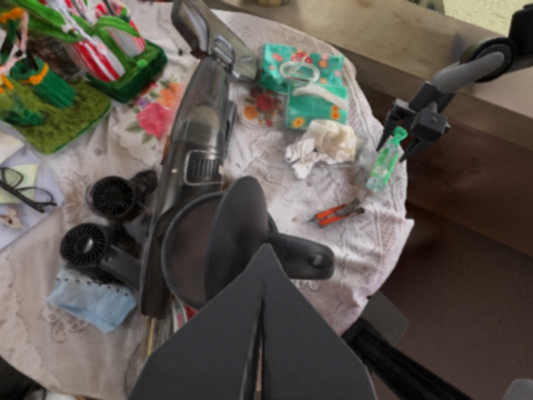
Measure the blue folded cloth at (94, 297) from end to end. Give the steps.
True span ≈ 14.3 cm
Edge pixels: (55, 277), (126, 315)
Span in pixels = sqrt((126 - 55)^2 + (315 - 277)^2) = 81 px
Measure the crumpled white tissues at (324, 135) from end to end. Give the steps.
True span ≈ 12.8 cm
Edge pixels: (307, 128), (357, 150)
Span in pixels = sqrt((357 - 307)^2 + (150 - 128)^2) = 55 px
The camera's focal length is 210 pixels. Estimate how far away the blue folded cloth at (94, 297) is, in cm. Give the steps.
Depth = focal length * true span / span in pixels = 210 * 14.3 / 81 = 37.1 cm
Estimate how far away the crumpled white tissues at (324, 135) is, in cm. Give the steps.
Depth = focal length * true span / span in pixels = 210 * 12.8 / 55 = 48.9 cm
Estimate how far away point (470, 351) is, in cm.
109.4
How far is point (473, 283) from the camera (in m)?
1.191
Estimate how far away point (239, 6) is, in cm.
67.9
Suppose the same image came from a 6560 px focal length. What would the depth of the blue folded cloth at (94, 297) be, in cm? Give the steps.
Depth = focal length * true span / span in pixels = 6560 * 14.3 / 81 = 1158.1 cm
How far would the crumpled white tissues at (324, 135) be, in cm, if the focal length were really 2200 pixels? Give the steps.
Depth = focal length * true span / span in pixels = 2200 * 12.8 / 55 = 512.0 cm
